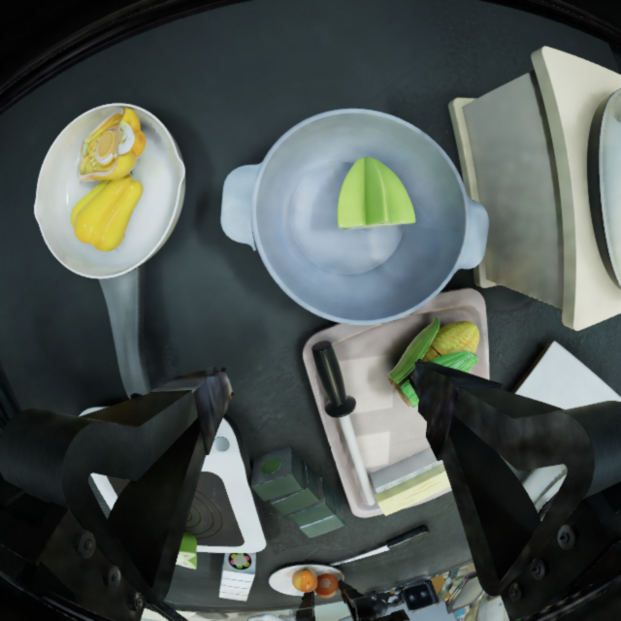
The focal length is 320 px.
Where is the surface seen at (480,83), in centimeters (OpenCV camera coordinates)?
(13.8, -18.3, 19.0)

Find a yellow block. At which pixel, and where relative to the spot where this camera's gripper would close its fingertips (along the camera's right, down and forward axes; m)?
(408,496), offset (0.084, 0.142, 0.133)

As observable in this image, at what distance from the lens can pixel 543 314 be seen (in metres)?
0.250

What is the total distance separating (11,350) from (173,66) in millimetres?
293

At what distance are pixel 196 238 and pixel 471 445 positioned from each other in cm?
20.1

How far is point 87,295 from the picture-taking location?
212 millimetres

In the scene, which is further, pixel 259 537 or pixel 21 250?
pixel 259 537

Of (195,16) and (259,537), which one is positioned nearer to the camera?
(195,16)

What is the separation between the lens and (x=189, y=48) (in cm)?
16.8

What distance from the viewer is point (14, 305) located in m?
0.206

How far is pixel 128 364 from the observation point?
19.0 centimetres

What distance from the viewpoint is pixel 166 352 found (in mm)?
230

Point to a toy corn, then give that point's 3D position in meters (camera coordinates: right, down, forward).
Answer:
(427, 337), at (0.082, 0.019, 0.215)

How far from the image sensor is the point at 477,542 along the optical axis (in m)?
0.061

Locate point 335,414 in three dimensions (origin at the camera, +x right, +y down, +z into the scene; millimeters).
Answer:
(18, 76, 225)

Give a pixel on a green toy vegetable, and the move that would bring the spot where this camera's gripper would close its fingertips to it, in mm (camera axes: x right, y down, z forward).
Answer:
[356, 207], offset (23, -85, 67)

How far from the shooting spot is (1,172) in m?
0.172

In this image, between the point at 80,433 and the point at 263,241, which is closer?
the point at 80,433

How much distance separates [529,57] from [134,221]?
36.7 cm

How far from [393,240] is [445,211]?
45mm
